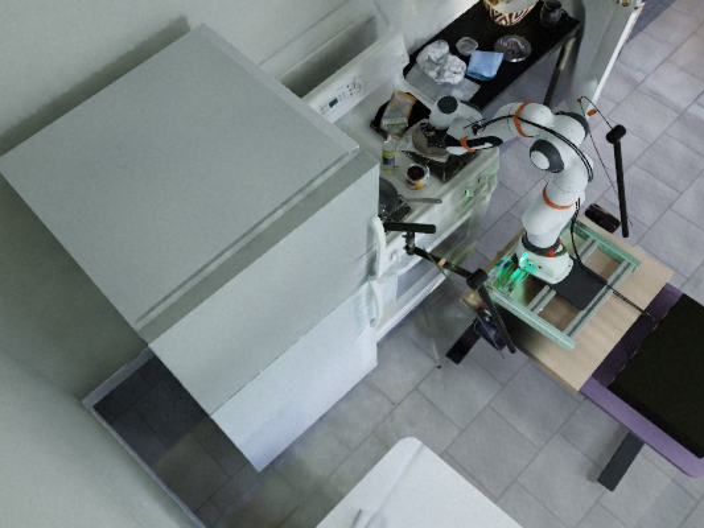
Question: For this image, is the camera closer to the spot at pixel <369, 170> or not, when compared with the fridge door at <260, 401>? Write 1 for yes and 0 for no.
Answer: 1

Question: What's the camera depth reading for the checked cloth at <407, 144>? Answer in m. Roughly is fine. Just the number.
Answer: 2.7

Question: What's the distance from my viewpoint to the striped bowl at <495, 16>? Answer in m. Roughly is fine. Just the number.
Answer: 3.1

Question: Q: distance between the checked cloth at <407, 144> and the fridge door at <260, 401>? Answer in m. Roughly is fine. Just the number.
Answer: 1.2

